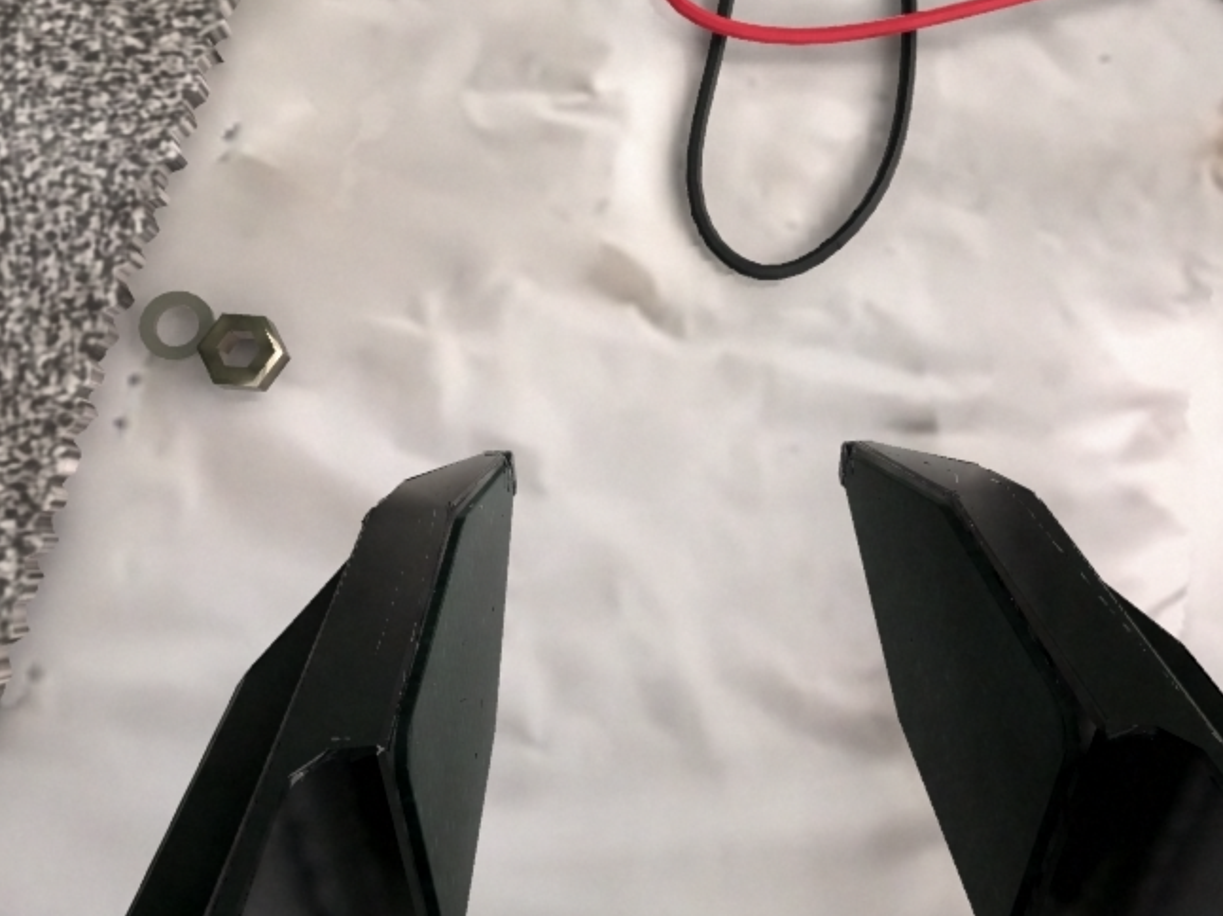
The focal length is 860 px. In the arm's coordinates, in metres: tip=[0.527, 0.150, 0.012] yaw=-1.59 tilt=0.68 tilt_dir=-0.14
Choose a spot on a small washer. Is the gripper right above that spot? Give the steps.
Small washer: pixel (188, 351)
Going straight down, the gripper lands at: (627, 496)
Gap right in the picture: about -0.081 m
Gap up in the picture: about 0.027 m
Picture right, in the arm's axes = (cos(yaw), sin(yaw)) = (cos(-1.59), sin(-1.59)) = (-0.019, -1.000)
Picture up, in the arm's axes = (-sin(yaw), cos(yaw)) = (1.000, -0.019)
Move = gap right * picture right + gap up * picture up = -0.081 * (-0.019, -1.000) + 0.027 * (1.000, -0.019) = (0.029, 0.080) m
New position = tip + move = (0.527, 0.150) + (0.029, 0.080) = (0.556, 0.230) m
Length of the move = sqrt(0.029^2 + 0.080^2) = 0.085 m
Lined up (within 0.02 m)? 0.085 >= 0.02, so no
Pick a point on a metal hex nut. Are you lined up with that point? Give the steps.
Metal hex nut: pixel (258, 381)
Going straight down, the gripper lands at: (627, 496)
Gap right in the picture: about -0.067 m
Gap up in the picture: about 0.022 m
Picture right, in the arm's axes = (cos(yaw), sin(yaw)) = (cos(-1.59), sin(-1.59)) = (-0.019, -1.000)
Picture up, in the arm's axes = (-sin(yaw), cos(yaw)) = (1.000, -0.019)
Move = gap right * picture right + gap up * picture up = -0.067 * (-0.019, -1.000) + 0.022 * (1.000, -0.019) = (0.023, 0.067) m
New position = tip + move = (0.527, 0.150) + (0.023, 0.067) = (0.550, 0.217) m
Length of the move = sqrt(0.023^2 + 0.067^2) = 0.071 m
Lined up (within 0.02 m)? 0.071 >= 0.02, so no
